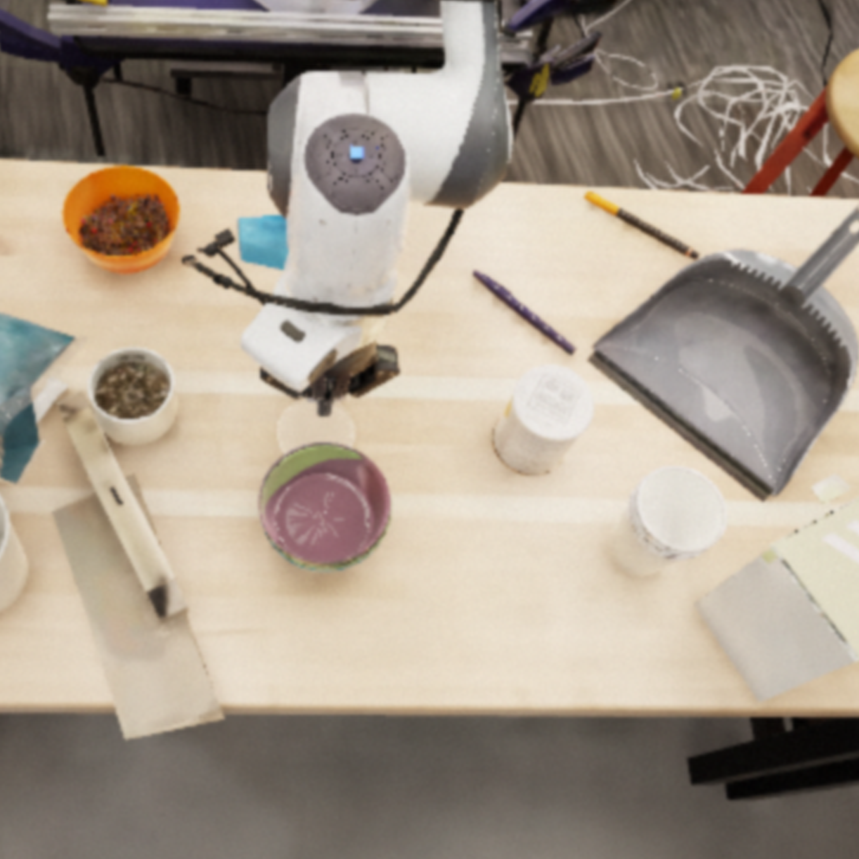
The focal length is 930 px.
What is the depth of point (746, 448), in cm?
95.3
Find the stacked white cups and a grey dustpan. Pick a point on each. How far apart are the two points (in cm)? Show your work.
Stacked white cups: at (651, 524), depth ≈ 88.9 cm
Grey dustpan: at (756, 401), depth ≈ 97.6 cm
Offset across the image ≈ 18.3 cm
Depth offset = 97.6 - 88.9 = 8.7 cm
Distance = √(offset across the image² + depth offset²) = √(18.3² + 8.7²) = 20.3 cm
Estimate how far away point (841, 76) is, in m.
1.663
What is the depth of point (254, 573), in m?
0.866
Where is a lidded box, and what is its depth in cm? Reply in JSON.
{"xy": [857, 602], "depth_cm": 72.9}
